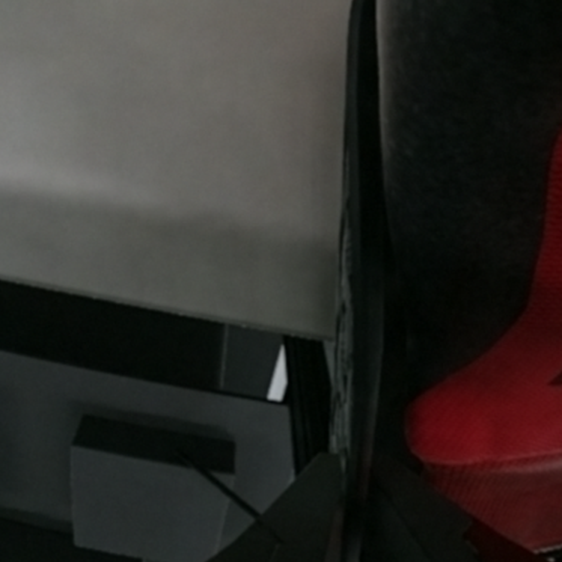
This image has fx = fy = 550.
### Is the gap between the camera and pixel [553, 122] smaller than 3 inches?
Yes.

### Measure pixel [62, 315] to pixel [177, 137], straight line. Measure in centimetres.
About 47.6 centimetres.

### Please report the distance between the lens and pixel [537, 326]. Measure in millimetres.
About 65 millimetres.

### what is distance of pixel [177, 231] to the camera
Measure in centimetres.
About 13.8 centimetres.

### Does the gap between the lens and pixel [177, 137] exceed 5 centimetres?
Yes.

